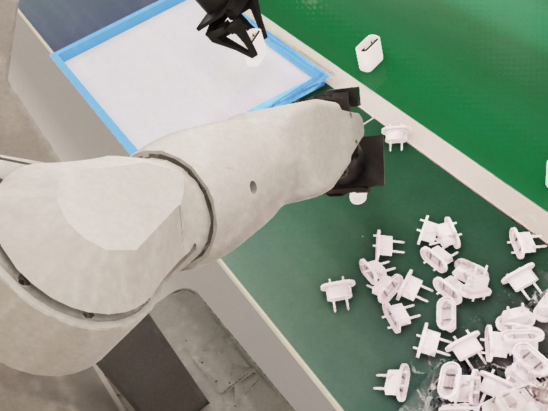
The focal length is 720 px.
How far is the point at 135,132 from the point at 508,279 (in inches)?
28.34

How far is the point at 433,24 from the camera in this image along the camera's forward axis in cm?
132.7

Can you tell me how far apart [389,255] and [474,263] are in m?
0.117

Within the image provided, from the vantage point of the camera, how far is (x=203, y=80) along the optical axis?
136.7 cm

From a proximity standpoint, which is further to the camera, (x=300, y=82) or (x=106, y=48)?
(x=106, y=48)

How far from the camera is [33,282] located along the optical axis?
1.207 ft

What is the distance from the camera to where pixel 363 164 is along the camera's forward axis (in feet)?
2.937

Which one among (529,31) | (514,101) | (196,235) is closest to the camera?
(196,235)

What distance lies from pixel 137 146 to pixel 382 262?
1.735 feet

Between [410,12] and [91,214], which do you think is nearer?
[91,214]

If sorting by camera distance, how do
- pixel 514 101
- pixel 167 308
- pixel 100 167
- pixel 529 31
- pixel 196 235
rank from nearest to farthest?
pixel 100 167, pixel 196 235, pixel 514 101, pixel 529 31, pixel 167 308

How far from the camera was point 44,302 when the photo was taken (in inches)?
14.69

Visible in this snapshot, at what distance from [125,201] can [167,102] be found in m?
0.959

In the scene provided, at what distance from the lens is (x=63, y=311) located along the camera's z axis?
0.377 m

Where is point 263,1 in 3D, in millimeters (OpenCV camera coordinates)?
(-23, -432, 1522)

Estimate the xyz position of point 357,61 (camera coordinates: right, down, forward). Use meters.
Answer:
(0.151, -0.261, 1.307)

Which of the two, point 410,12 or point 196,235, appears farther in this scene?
point 410,12

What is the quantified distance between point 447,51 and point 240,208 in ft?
2.790

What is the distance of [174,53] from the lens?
4.765 ft

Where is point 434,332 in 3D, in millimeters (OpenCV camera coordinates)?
(197, 157, 884)

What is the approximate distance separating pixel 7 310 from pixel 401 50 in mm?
1052

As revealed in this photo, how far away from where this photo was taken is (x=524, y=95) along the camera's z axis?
3.761 feet

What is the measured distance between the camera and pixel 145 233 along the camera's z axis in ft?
1.349
